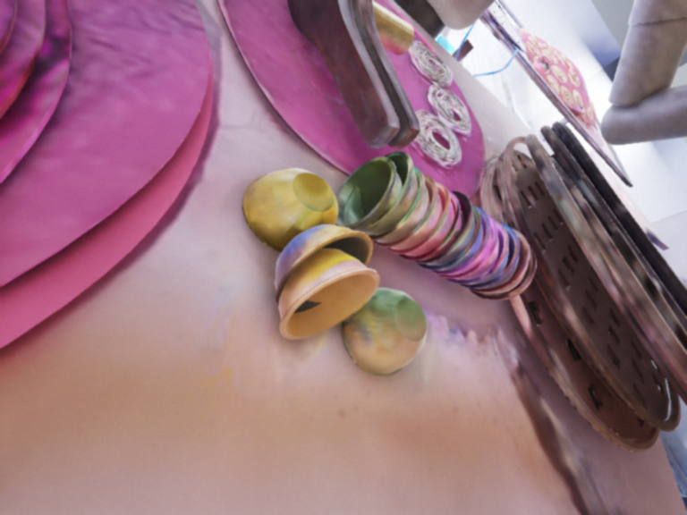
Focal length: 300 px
<question>For this image, determine the depth of the small green container seen at (394, 333).</question>
<answer>Maybe 17.3 cm.</answer>
<question>Tell me how far into the scene pixel (277, 93) sits, measured from the camera.</question>
<answer>23.3 cm or so.</answer>
<question>Which is further into the scene, pixel (637, 128) or pixel (685, 371)?</question>
<answer>The farther one is pixel (637, 128).</answer>
